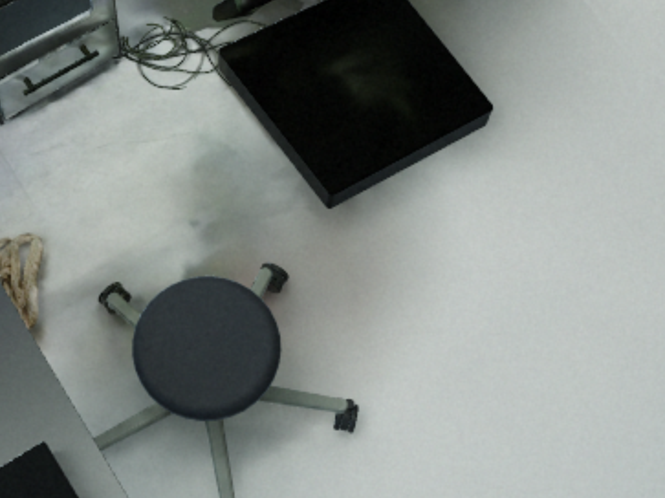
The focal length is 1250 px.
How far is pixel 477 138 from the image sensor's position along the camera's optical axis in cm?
316.9

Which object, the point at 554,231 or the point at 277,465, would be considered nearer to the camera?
the point at 277,465

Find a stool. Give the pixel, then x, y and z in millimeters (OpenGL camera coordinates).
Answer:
(224, 330), at (-216, -163, -2494)

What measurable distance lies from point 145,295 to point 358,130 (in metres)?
0.650

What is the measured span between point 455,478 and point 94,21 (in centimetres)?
135.8

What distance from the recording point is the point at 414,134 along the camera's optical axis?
10.003ft

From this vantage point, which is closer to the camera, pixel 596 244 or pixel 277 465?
pixel 277 465

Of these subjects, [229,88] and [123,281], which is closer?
[123,281]

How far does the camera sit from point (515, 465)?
2.860 m

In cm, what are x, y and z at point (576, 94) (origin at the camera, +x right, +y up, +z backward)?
(62.7, 39.9, -324.1)

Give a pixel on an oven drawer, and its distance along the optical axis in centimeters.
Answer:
(55, 70), 300.3 centimeters

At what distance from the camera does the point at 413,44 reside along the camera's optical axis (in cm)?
314.4

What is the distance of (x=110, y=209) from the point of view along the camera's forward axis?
118.68 inches

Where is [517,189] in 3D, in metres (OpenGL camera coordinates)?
(0.459, 0.148, -3.124)

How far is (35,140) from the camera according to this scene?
3.068m

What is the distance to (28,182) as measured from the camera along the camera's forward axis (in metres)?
3.024

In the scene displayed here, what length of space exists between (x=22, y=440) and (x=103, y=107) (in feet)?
4.066

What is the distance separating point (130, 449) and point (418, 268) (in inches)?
31.72

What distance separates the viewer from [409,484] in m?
2.824
